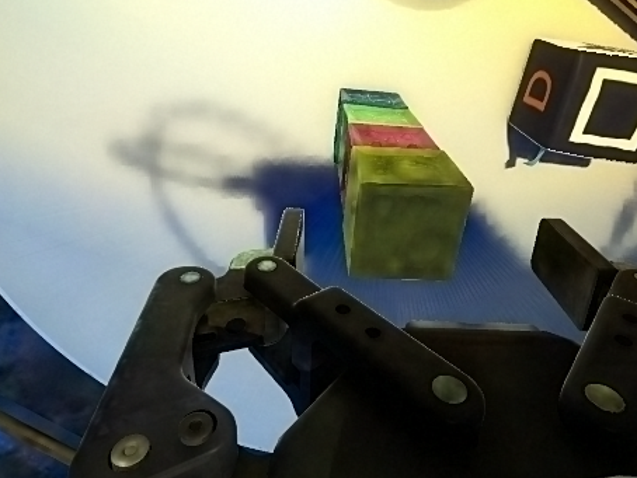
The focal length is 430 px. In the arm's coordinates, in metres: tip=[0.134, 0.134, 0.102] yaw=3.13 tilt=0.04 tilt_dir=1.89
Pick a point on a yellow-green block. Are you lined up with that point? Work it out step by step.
Yellow-green block: pixel (414, 215)
Where the gripper would land: (400, 190)
Gap right in the picture ≈ 0.008 m
Gap up in the picture ≈ -0.013 m
Picture right, in the arm's axes = (cos(yaw), sin(yaw)) = (cos(3.13), sin(3.13)) = (-1.000, 0.012)
Picture up, in the arm's axes = (-sin(yaw), cos(yaw)) = (-0.012, -1.000)
Move = gap right × picture right + gap up × picture up = 0.008 × (-1.000, 0.012) + (-0.013) × (-0.012, -1.000) = (-0.008, 0.013) m
New position = tip + move = (0.134, 0.134) + (-0.008, 0.013) = (0.126, 0.147) m
Distance to move = √((-0.008)² + 0.013²) = 0.015 m
Lined up (within 0.02 m)? 0.015 < 0.02, so yes
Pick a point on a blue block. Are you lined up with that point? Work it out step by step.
Blue block: pixel (376, 98)
Where the gripper would land: (400, 190)
Gap right in the picture ≈ 0.008 m (measured in the arm's xy plane; from this camera angle, the point appears left of the landing spot)
Gap up in the picture ≈ 0.002 m
Picture right, in the arm's axes = (cos(yaw), sin(yaw)) = (cos(3.13), sin(3.13)) = (-1.000, 0.012)
Picture up, in the arm's axes = (-sin(yaw), cos(yaw)) = (-0.012, -1.000)
Move = gap right × picture right + gap up × picture up = 0.008 × (-1.000, 0.012) + 0.002 × (-0.012, -1.000) = (-0.008, -0.002) m
New position = tip + move = (0.134, 0.134) + (-0.008, -0.002) = (0.126, 0.132) m
Distance to move = √((-0.008)² + (-0.002)²) = 0.008 m
Lined up (within 0.02 m)? 0.008 < 0.02, so yes
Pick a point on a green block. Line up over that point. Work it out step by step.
Green block: pixel (397, 119)
Where the gripper would land: (400, 190)
Gap right in the picture ≈ 0.017 m
Gap up in the picture ≈ 0.001 m
Picture right, in the arm's axes = (cos(yaw), sin(yaw)) = (cos(3.13), sin(3.13)) = (-1.000, 0.012)
Picture up, in the arm's axes = (-sin(yaw), cos(yaw)) = (-0.012, -1.000)
Move = gap right × picture right + gap up × picture up = 0.017 × (-1.000, 0.012) + 0.001 × (-0.012, -1.000) = (-0.017, -0.001) m
New position = tip + move = (0.134, 0.134) + (-0.017, -0.001) = (0.117, 0.133) m
Distance to move = √((-0.017)² + (-0.001)²) = 0.017 m
Lined up to begin with (within 0.02 m)? 0.017 < 0.02, so yes
